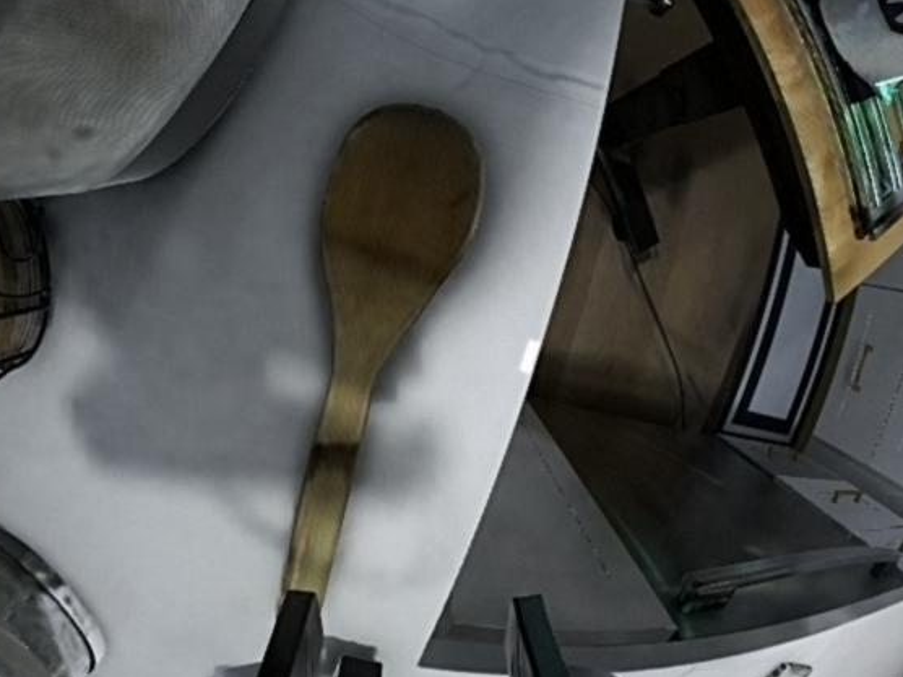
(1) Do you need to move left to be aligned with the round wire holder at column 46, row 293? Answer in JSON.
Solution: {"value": true}
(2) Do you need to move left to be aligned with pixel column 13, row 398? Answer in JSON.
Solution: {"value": true}
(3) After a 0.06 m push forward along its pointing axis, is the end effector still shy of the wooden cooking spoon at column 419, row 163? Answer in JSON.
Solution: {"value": true}
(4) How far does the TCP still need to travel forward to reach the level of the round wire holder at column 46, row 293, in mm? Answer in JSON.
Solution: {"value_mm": 91}
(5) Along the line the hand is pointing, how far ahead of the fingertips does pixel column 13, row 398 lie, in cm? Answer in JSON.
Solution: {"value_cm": 10.3}
